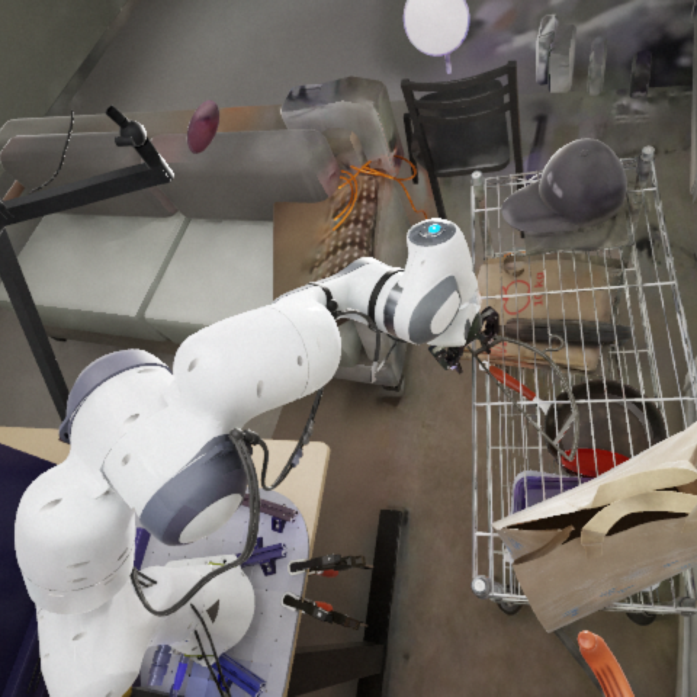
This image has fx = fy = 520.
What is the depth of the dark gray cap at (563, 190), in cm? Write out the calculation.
True size ~ 15.8 cm
Endpoints: (544, 170), (596, 225)
Size in pixels = sqrt((596 - 544)**2 + (225 - 170)**2) = 76 px
Distance = focal length * true size / size in pixels = 520 * 15.8 / 76 = 108.1 cm
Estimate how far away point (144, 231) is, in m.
2.321
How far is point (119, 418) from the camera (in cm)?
49.4
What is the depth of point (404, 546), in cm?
187.8
